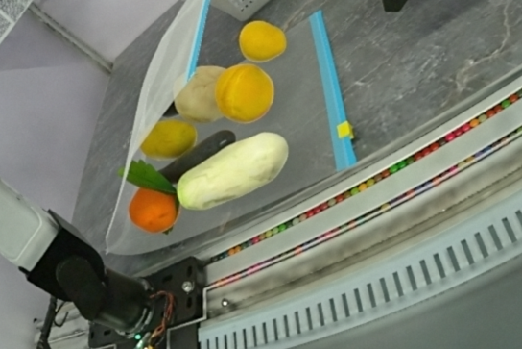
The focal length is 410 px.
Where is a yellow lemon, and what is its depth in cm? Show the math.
Position in the image: (259, 42)
Edges: (240, 41), (285, 41)
Size in the image = 285 - 240 = 45 px
True size ~ 5.7 cm
Distance from the camera = focal length * true size / size in the image = 410 * 5.7 / 45 = 51.9 cm
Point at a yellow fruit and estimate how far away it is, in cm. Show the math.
Position in the image: (249, 87)
Edges: (215, 93), (273, 93)
Size in the image = 273 - 215 = 58 px
True size ~ 6.2 cm
Distance from the camera = focal length * true size / size in the image = 410 * 6.2 / 58 = 43.8 cm
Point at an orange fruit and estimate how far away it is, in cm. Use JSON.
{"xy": [154, 213], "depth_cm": 42.0}
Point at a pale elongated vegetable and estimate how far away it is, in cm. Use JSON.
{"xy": [238, 171], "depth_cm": 36.4}
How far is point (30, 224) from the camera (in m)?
0.320
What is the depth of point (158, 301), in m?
0.403
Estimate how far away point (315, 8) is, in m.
0.530
